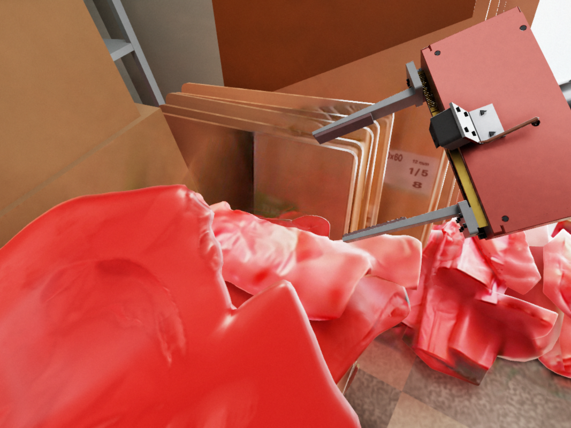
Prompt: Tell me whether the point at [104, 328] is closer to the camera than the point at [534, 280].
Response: yes

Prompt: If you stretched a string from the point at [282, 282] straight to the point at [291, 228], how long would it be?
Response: Roughly 232 mm.

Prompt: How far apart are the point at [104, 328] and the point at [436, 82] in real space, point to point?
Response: Roughly 308 mm in a straight line.

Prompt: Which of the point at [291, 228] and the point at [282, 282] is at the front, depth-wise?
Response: Closer: the point at [282, 282]

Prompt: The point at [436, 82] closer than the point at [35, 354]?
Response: no

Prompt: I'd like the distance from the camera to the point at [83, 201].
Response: The depth is 289 mm.

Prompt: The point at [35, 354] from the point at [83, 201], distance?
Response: Around 127 mm, point to point.

